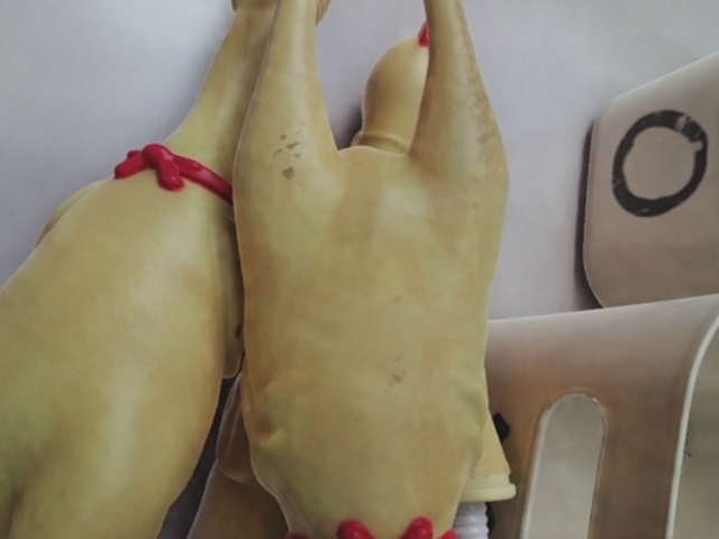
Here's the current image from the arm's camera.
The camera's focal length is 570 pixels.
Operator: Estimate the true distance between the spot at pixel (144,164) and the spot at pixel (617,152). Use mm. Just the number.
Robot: 282
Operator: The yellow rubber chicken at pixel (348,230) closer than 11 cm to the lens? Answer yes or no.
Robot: no
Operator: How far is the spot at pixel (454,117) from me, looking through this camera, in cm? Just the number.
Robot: 17.3
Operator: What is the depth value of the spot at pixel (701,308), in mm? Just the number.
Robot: 184
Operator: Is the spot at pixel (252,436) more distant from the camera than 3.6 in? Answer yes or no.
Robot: yes
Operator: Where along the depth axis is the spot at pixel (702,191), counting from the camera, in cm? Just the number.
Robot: 29.5
